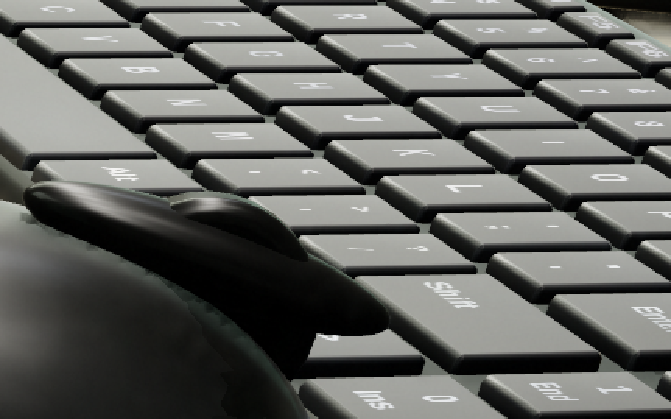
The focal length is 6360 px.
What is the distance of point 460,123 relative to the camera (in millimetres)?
735

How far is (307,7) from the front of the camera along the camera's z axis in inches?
31.55

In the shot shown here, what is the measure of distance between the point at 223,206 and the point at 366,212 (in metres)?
0.109

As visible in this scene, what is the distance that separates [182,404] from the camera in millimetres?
558

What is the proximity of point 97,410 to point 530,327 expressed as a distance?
91 mm

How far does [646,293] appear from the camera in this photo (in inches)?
25.67

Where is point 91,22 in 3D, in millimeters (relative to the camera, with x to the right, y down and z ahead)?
(-30, -23, 784)

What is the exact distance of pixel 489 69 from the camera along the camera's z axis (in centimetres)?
76.7

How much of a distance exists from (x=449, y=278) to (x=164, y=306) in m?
0.092

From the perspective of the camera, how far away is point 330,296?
1.891 ft

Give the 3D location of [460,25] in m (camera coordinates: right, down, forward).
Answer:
(0.016, -0.023, 0.794)

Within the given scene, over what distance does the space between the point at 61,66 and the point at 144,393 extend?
0.206 m

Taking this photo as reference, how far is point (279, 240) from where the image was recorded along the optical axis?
57.6 centimetres

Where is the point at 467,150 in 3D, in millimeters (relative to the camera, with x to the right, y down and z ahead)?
(15, -7, 719)

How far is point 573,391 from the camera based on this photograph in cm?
60.9

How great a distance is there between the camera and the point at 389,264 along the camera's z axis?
0.659m
